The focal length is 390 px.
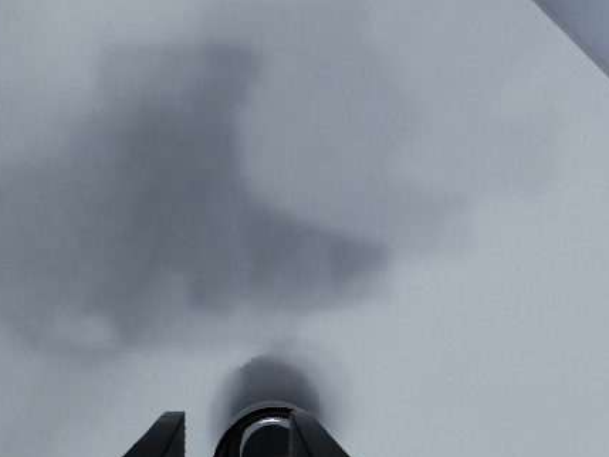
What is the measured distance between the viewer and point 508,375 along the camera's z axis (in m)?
0.202

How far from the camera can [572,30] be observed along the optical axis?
252mm

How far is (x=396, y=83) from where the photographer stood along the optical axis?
0.223m

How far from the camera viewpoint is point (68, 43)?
196 mm

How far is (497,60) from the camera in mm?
235

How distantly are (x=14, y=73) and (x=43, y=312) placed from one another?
0.132 m

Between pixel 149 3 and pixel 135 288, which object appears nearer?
pixel 135 288

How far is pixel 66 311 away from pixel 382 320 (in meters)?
0.152

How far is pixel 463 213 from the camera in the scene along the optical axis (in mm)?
214

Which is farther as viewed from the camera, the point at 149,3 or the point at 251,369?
the point at 149,3

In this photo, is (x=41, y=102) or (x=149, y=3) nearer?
(x=41, y=102)

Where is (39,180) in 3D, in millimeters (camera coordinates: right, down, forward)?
(-138, -24, 179)

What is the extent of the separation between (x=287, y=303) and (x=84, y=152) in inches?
5.11

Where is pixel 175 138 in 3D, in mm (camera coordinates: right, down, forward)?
(-70, -47, 196)

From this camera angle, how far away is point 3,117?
0.182 m

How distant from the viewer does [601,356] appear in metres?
0.211

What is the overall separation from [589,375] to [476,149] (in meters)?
0.115

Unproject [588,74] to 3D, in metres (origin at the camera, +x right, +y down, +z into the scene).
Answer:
(0.144, -0.081, 0.241)

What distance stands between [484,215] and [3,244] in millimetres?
240

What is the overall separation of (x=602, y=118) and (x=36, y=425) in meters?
0.318

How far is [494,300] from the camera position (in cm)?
20.8
